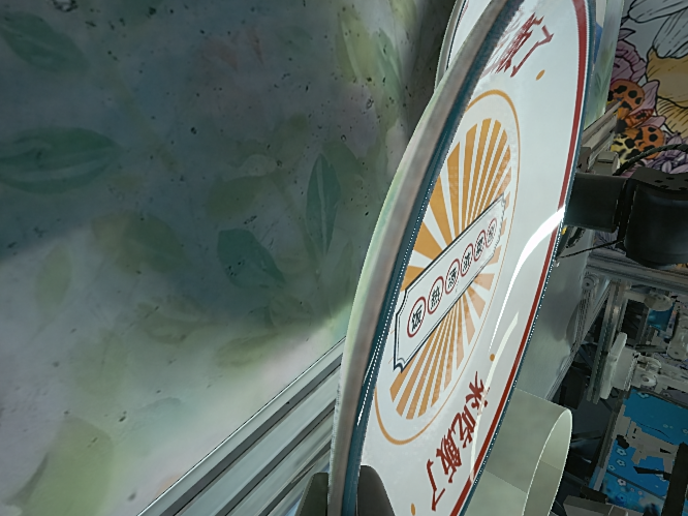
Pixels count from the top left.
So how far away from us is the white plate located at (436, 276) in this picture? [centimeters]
About 13.3 cm from the camera.
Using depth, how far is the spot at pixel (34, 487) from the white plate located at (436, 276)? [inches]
They're about 6.2 in apart.
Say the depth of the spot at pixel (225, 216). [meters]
I'd estimate 0.176 m.
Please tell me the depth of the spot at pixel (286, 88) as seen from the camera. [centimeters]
About 18.3 cm.
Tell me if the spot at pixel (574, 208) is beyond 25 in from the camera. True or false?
False
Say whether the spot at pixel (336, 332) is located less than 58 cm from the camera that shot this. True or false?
True
